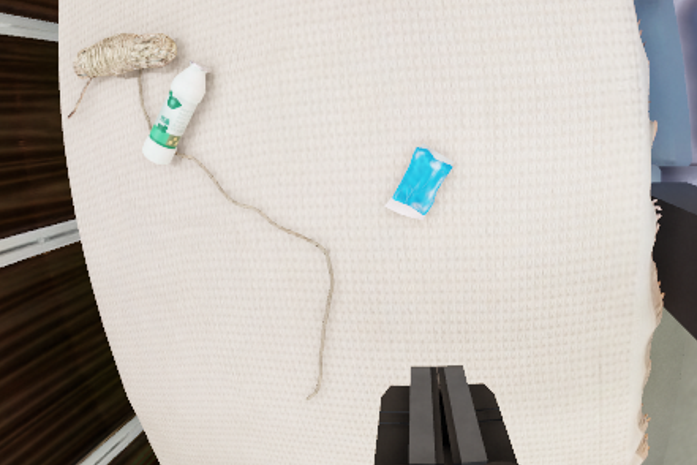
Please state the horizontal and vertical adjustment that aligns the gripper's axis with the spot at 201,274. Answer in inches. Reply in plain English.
Aligning the claw with the spot at 201,274 in the tool frame takes 10 inches left and 4 inches down.
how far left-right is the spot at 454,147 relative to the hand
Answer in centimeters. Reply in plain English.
For the fingers to line up with the spot at 454,147, the hand should shift 4 centimeters right.
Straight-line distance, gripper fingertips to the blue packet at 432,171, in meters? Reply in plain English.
Straight-line range from the fingertips to the blue packet at 432,171: 0.30 meters.
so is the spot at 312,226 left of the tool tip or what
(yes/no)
Yes.
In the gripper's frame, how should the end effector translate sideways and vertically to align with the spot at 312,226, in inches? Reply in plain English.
The in-plane displacement from the gripper axis to the spot at 312,226 amounts to 4 inches left and 2 inches down.
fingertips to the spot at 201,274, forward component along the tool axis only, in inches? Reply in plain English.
Moving straight along its axis, the tool tip reaches the level of the spot at 201,274 after 14 inches.
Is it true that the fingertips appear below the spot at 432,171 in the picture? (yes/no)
Yes.
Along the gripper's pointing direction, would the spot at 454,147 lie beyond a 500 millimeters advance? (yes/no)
No.
